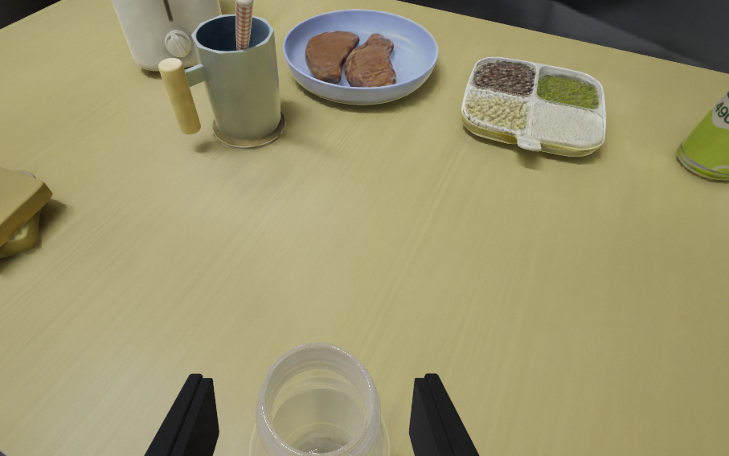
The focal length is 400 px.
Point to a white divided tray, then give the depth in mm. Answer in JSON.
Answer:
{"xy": [559, 104], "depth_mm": 522}

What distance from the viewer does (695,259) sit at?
411 mm

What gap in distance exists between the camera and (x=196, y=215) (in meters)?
0.39

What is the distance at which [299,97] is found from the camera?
0.53 meters

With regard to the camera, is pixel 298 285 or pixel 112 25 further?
pixel 112 25

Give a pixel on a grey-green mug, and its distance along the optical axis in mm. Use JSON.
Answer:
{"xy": [235, 76], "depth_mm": 402}

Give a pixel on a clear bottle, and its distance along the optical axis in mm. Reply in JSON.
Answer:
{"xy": [330, 442], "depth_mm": 242}

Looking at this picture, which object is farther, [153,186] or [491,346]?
[153,186]

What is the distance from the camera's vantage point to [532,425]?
29.7 cm

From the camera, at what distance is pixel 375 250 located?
0.39 m

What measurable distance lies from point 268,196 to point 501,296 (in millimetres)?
246

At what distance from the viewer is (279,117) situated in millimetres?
483

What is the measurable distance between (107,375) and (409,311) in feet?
0.82

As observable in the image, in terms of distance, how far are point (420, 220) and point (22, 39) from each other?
0.68 meters

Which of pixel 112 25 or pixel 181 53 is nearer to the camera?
pixel 181 53

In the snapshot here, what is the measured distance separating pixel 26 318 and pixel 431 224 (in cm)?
37.7

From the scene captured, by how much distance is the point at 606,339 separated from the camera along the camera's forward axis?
348 mm

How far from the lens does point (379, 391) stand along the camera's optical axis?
0.30 metres

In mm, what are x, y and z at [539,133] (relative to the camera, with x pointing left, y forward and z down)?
(-193, 483, -104)

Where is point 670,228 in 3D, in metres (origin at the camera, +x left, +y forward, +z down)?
(-0.299, 0.434, 0.002)
